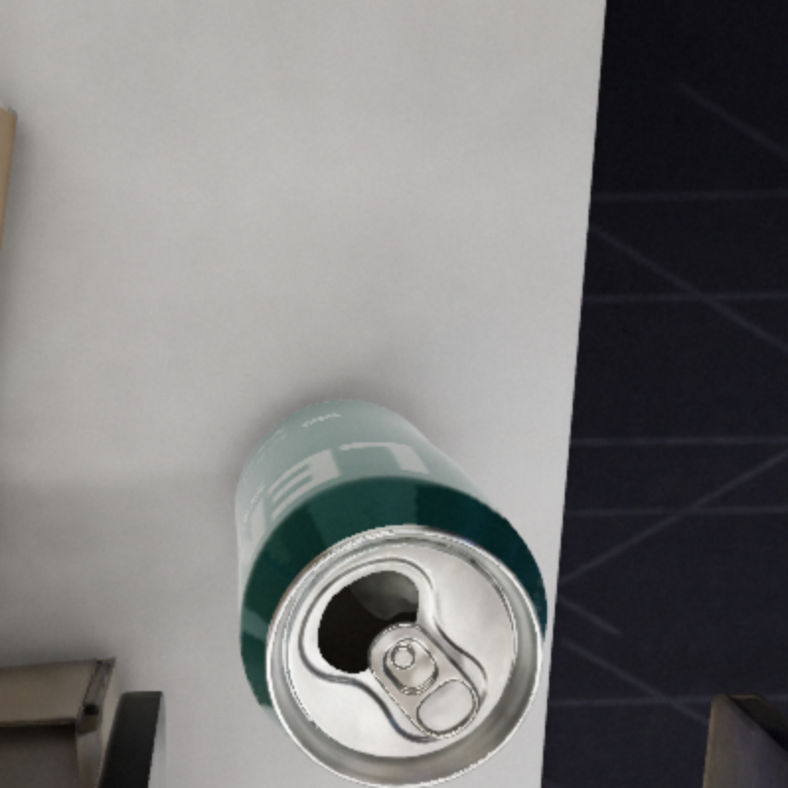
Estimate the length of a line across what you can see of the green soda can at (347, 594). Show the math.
True size ≈ 6.2 cm
Edge pixels: (239, 598), (544, 589)
Size in the image = √((544 - 239)² + (598 - 589)²) = 305 px
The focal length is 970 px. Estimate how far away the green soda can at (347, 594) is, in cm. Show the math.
Distance = focal length · true size / size in the image = 970 · 6.2 / 305 = 19.7 cm
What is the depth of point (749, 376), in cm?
107.5
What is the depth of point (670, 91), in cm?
101.9
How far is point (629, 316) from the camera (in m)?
1.059
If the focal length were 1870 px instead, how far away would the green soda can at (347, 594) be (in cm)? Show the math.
Distance = focal length · true size / size in the image = 1870 · 6.2 / 305 = 38.0 cm
